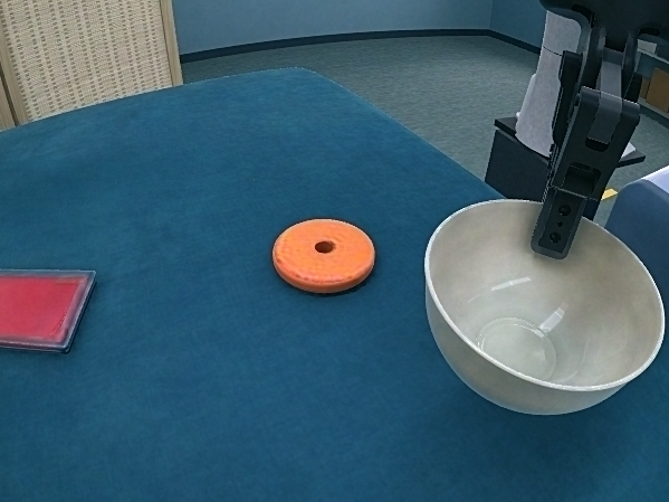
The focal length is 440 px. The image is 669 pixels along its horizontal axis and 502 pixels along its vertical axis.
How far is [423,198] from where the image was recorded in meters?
0.468

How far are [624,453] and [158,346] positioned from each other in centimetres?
34.4

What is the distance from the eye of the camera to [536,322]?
230 millimetres

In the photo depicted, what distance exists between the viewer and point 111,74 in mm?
973

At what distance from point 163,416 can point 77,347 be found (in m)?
0.100

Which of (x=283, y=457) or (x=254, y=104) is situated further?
(x=254, y=104)

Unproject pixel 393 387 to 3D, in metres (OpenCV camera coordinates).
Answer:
(0.040, 0.092, 0.288)

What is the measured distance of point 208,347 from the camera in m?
0.309

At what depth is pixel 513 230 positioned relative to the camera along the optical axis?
23.2cm

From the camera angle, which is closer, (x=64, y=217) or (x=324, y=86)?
(x=64, y=217)

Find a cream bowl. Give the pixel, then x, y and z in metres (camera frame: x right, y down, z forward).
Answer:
(525, 318), at (0.108, 0.038, 0.233)

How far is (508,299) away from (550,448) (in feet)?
0.363

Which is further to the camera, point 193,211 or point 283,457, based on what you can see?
point 193,211

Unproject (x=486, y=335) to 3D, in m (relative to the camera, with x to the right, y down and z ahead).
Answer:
(0.082, 0.046, 0.226)

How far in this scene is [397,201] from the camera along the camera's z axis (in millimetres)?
461

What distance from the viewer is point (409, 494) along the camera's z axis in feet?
0.751

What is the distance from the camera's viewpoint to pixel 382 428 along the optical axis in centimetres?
26.4

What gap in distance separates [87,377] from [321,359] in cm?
17.2

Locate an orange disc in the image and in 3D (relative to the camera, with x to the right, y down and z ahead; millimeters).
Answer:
(312, 242), at (-19, -8, 383)
